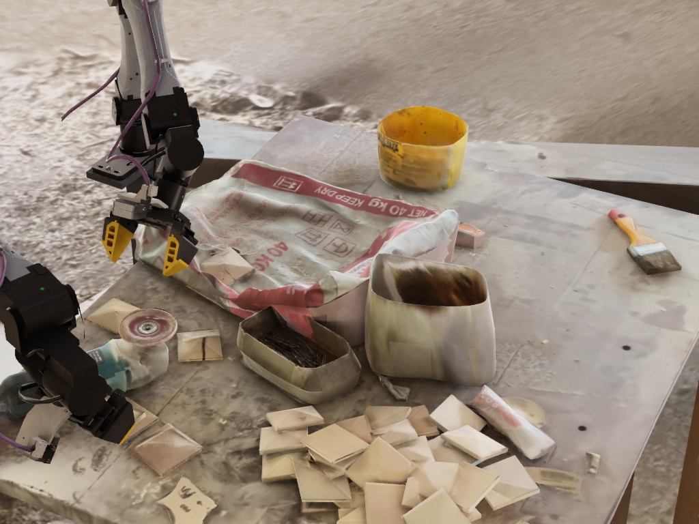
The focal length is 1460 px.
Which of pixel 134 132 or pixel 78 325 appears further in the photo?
pixel 134 132

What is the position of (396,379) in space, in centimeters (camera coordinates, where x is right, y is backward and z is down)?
(7.0, -217.1, 17.5)

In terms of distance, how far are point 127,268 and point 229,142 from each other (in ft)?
1.516

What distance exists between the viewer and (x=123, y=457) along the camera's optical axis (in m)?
2.026

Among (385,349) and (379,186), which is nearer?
(385,349)

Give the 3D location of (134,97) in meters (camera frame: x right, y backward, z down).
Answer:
(-0.376, -2.549, -0.289)

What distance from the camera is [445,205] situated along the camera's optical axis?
2.571 metres

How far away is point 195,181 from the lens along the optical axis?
154.94 inches

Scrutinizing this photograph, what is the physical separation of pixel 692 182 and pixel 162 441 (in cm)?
213.1

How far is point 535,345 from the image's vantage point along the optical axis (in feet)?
7.349

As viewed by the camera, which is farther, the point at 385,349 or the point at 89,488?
the point at 385,349

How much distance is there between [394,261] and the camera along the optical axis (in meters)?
2.171

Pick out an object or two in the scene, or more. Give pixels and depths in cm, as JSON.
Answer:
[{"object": "paintbrush", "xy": [638, 249], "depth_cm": 244.2}, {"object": "teal angle grinder", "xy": [145, 333], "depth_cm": 211.1}]

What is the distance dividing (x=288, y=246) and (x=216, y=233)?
0.130 m

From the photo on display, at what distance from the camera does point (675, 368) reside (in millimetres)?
2196

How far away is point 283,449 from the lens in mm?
2004

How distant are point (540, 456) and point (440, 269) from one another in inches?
12.84

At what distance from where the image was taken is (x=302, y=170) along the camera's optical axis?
2.667 metres
